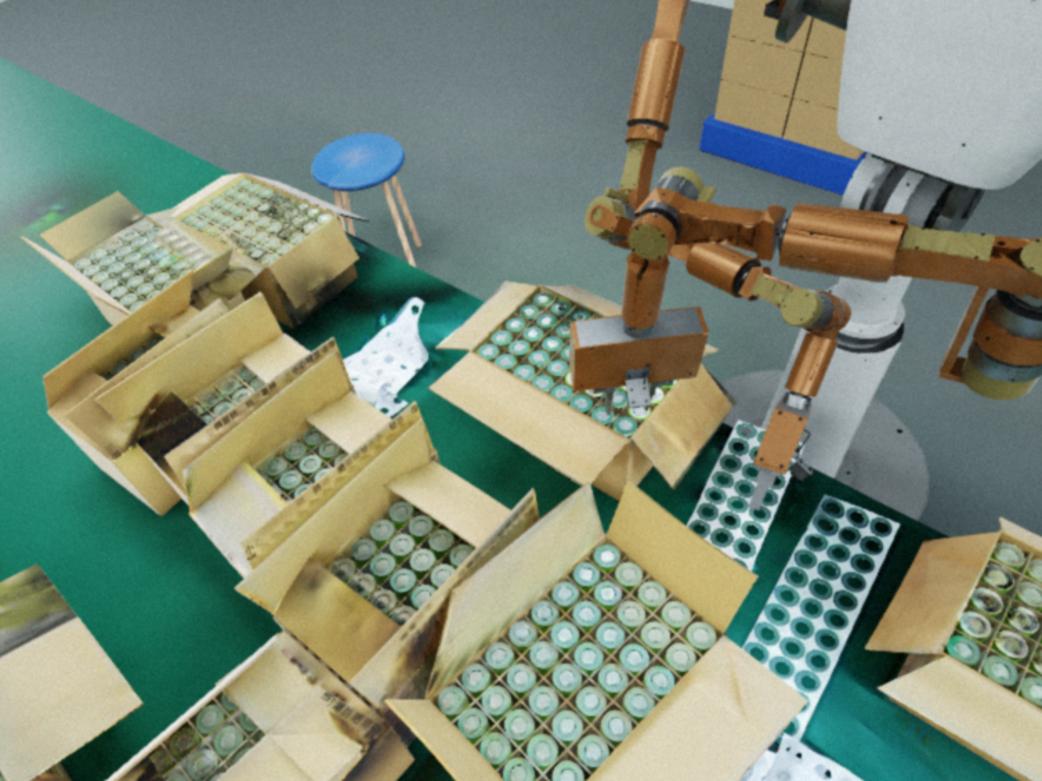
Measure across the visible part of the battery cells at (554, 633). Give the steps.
Actual span ≈ 10.0 cm
Edges: (552, 667), (557, 585)
Span in pixels = √((557 - 552)² + (667 - 585)²) = 82 px
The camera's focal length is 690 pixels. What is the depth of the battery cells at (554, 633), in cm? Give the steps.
Depth = focal length · actual span / span in pixels = 690 · 10.0 / 82 = 84.1 cm
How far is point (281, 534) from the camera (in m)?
0.829
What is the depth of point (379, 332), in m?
1.309
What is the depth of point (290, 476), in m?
0.978
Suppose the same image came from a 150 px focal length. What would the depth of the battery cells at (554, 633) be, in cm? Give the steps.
Depth = focal length · actual span / span in pixels = 150 · 10.0 / 82 = 18.3 cm
